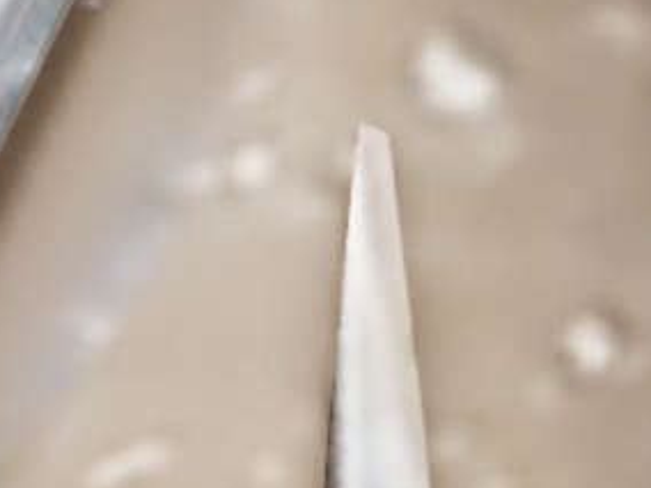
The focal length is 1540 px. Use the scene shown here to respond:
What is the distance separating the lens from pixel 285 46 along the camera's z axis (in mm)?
155

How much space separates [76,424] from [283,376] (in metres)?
0.021

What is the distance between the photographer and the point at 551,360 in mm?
152

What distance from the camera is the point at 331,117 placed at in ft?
0.507

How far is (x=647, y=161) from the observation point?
155mm

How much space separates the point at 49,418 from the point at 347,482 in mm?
30

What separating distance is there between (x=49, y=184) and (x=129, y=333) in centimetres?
1.7

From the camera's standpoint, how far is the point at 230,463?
15.0cm

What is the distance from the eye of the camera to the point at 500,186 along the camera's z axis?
0.154 metres

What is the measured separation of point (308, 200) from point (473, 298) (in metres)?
0.019

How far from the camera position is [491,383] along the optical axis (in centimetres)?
15.2

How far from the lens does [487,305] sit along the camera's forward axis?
0.501 feet

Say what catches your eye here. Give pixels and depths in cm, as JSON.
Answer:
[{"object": "blue scissors", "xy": [381, 438], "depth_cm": 14.7}]

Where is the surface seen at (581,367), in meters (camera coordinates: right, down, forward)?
(0.025, 0.012, 0.152)

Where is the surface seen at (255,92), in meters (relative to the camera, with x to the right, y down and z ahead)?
(-0.007, -0.015, 0.155)
